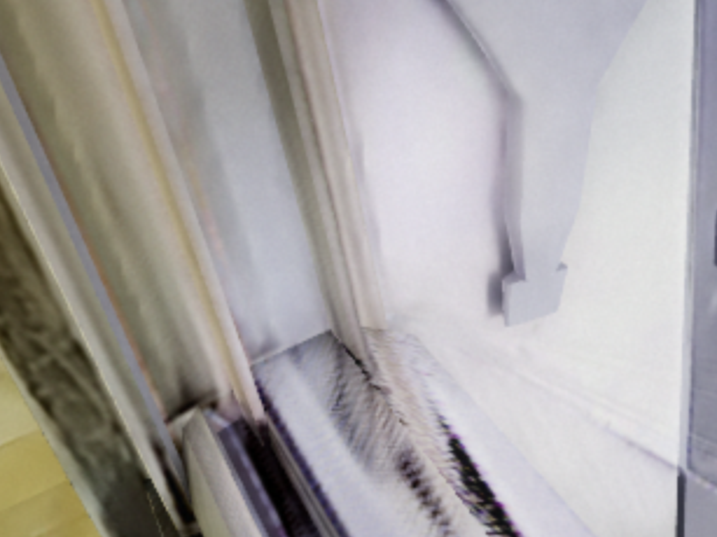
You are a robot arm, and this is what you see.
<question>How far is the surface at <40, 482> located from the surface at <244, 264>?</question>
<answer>144.2 cm.</answer>
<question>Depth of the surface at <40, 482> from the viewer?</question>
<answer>150.8 cm.</answer>
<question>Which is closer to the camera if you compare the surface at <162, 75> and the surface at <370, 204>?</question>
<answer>The surface at <162, 75>.</answer>
